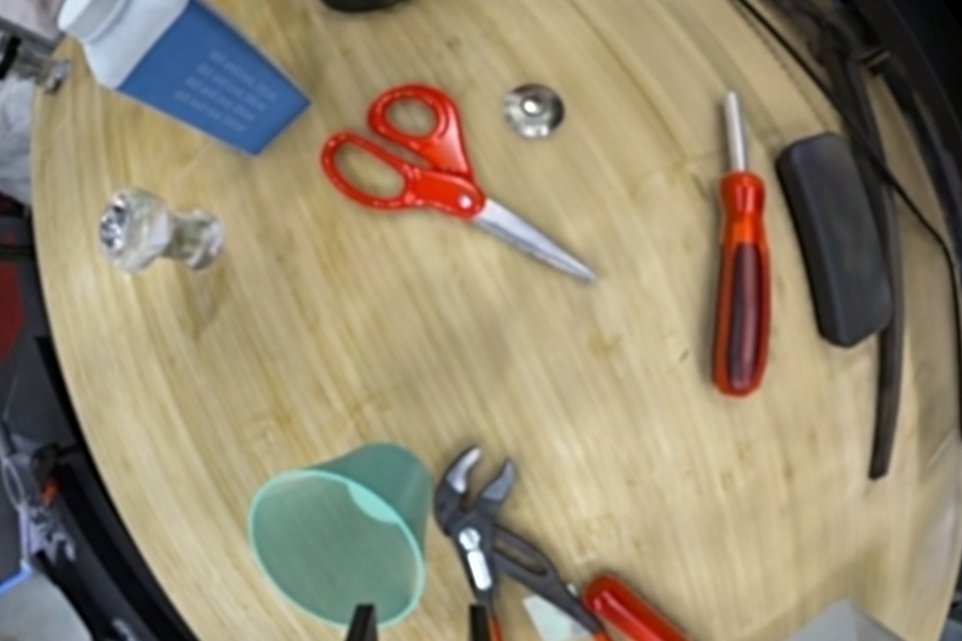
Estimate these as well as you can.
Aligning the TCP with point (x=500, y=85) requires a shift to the right.
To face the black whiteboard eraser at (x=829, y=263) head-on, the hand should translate 21 cm to the right and 14 cm up.
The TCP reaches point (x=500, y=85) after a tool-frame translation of 4 cm to the right, 23 cm up and 9 cm forward.
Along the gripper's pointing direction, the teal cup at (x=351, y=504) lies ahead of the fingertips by 11 cm.
